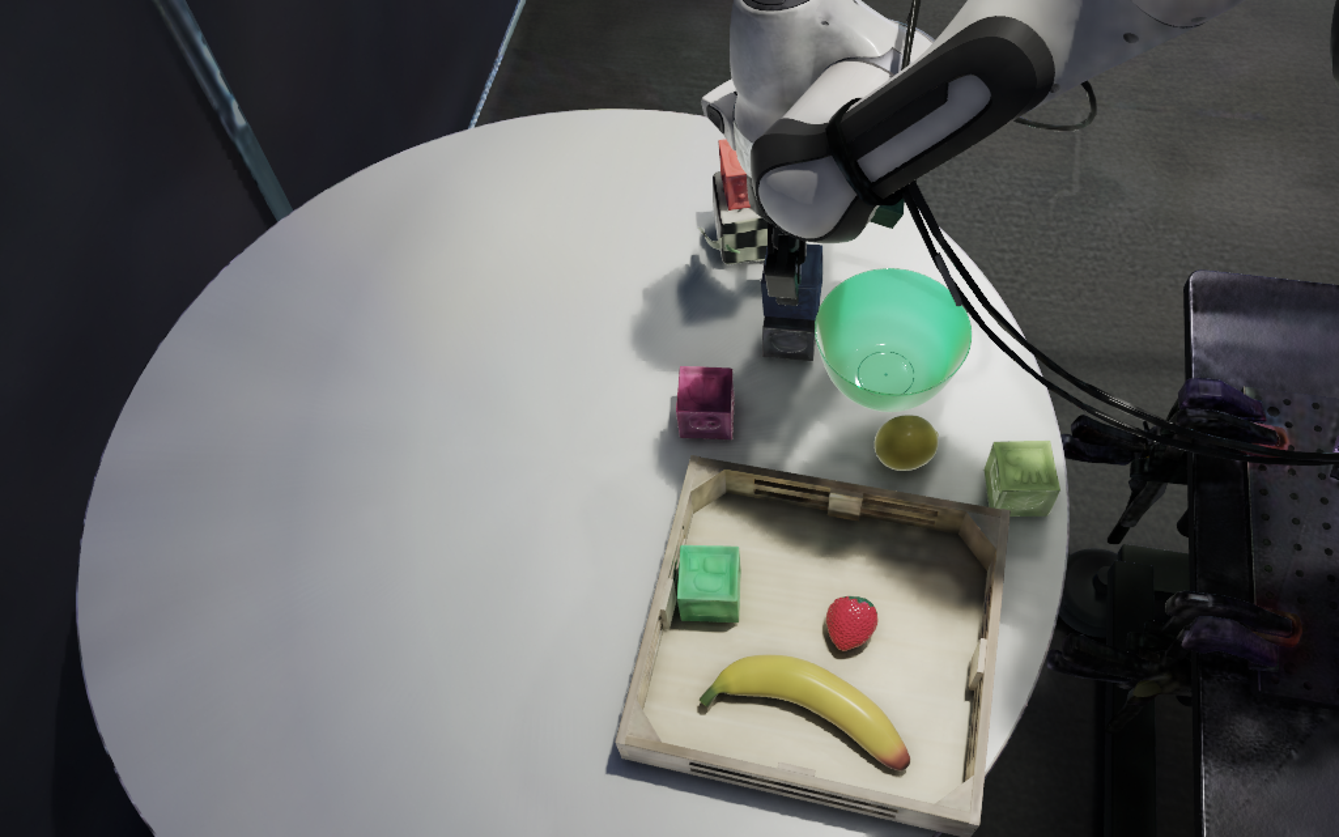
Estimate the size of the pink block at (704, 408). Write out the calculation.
True span ≈ 7.4 cm
Edges: (703, 439), (706, 367)
Apparent span = √((706 − 703)² + (439 − 367)²) = 72 px
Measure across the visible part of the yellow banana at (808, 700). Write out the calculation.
True span ≈ 15.6 cm
Edges: (721, 671), (896, 730)
Apparent span = √((896 − 721)² + (730 − 671)²) = 185 px
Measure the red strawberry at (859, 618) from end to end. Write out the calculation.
True span ≈ 4.7 cm
Edges: (827, 629), (877, 612)
Apparent span = √((877 − 827)² + (629 − 612)²) = 53 px
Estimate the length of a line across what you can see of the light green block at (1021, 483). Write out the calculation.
True span ≈ 7.4 cm
Edges: (1021, 441), (1021, 516)
Apparent span = 516 − 441 = 75 px
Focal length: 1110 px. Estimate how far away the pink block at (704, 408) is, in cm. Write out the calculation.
Depth = focal length × true span / apparent span = 1110 × 7.4 / 72 = 114.1 cm
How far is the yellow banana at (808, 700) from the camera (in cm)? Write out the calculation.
Depth = focal length × true span / apparent span = 1110 × 15.6 / 185 = 93.6 cm
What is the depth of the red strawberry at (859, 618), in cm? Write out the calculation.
Depth = focal length × true span / apparent span = 1110 × 4.7 / 53 = 98.4 cm
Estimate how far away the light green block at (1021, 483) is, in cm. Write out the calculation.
Depth = focal length × true span / apparent span = 1110 × 7.4 / 75 = 109.5 cm
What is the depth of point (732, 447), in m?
1.13
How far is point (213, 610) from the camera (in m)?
1.08
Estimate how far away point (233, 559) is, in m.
1.11
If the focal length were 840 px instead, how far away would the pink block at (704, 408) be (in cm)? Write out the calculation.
Depth = focal length × true span / apparent span = 840 × 7.4 / 72 = 86.3 cm
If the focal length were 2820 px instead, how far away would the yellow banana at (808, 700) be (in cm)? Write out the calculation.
Depth = focal length × true span / apparent span = 2820 × 15.6 / 185 = 237.8 cm
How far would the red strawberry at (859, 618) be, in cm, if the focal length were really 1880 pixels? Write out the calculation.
Depth = focal length × true span / apparent span = 1880 × 4.7 / 53 = 166.7 cm
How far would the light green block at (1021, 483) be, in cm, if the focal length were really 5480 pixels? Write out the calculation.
Depth = focal length × true span / apparent span = 5480 × 7.4 / 75 = 540.7 cm
